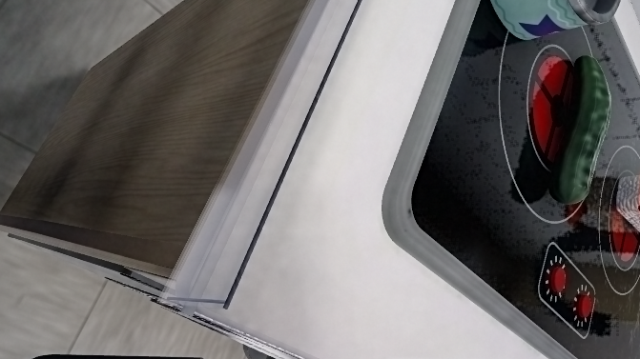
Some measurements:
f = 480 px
farther from camera: the spot at pixel <344, 237> than the green cucumber seen at <586, 78>? Answer in JSON. Answer: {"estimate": false}
How far away does the spot at pixel <561, 163> sit from the point where this was shot? [cm] A rough figure will do. Answer in JSON. Answer: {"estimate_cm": 22}
What's the z-distance of the spot at pixel <60, 162> from the camera? [cm] A rough figure will do. Answer in JSON. Answer: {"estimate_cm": 52}
What margin of depth does the spot at pixel <89, 113> have over the spot at pixel <385, 338>? [cm] A rough figure will do. Answer in JSON. Answer: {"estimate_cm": 40}
Can you see whether the spot at pixel <5, 306> or the spot at pixel <634, 86> is farther from the camera? Answer in JSON. Answer: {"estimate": "spot at pixel <5, 306>"}
